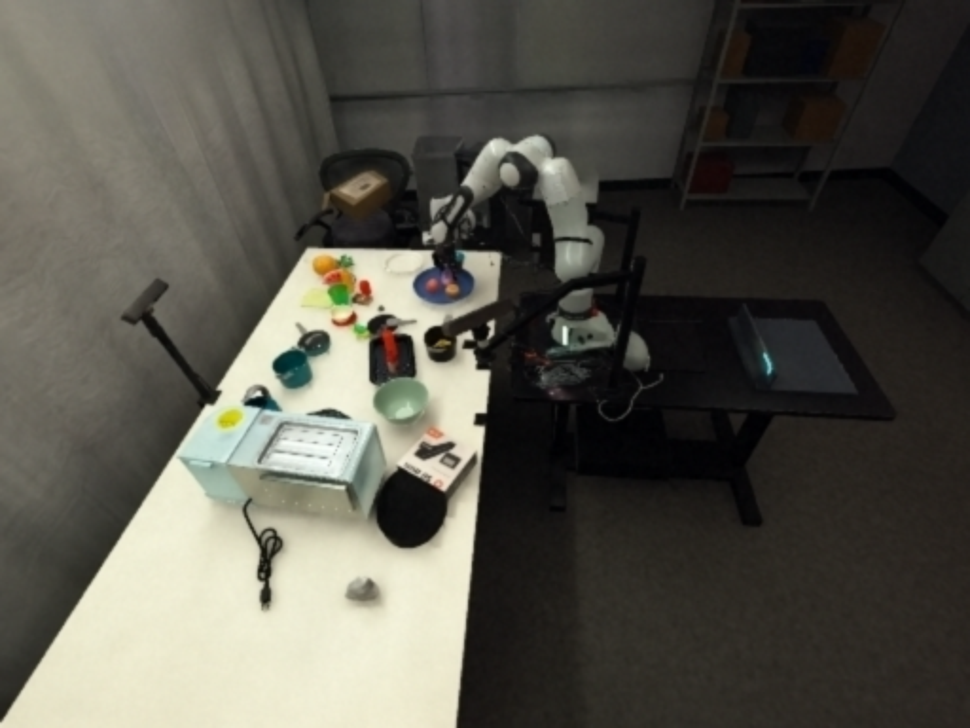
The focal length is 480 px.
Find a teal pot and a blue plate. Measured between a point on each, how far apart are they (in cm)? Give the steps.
Teal pot: at (296, 374), depth ~ 156.4 cm
Blue plate: at (463, 279), depth ~ 202.6 cm
Difference across the image ~ 64.6 cm
Depth difference = 202.6 - 156.4 = 46.2 cm
Distance = sqrt(difference across the image**2 + depth difference**2) = sqrt(64.6**2 + 46.2**2) = 79.4 cm
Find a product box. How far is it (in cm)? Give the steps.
Pixel: (421, 488)
Edge pixels: (392, 541), (450, 437)
Span in the image = sqrt((450 - 392)**2 + (541 - 437)**2) = 119 px
Physical span ~ 31.9 cm
Distance from the camera = focal length * physical span / span in the image = 480 * 31.9 / 119 = 128.7 cm
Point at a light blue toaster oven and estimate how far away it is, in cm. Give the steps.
Pixel: (239, 480)
Edge pixels: (185, 444), (384, 468)
Span in the image = sqrt((384 - 185)**2 + (468 - 444)**2) = 200 px
Physical span ~ 48.5 cm
Distance from the camera = focal length * physical span / span in the image = 480 * 48.5 / 200 = 116.4 cm
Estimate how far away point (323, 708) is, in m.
0.97
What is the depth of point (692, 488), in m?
2.17
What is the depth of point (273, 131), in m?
2.58
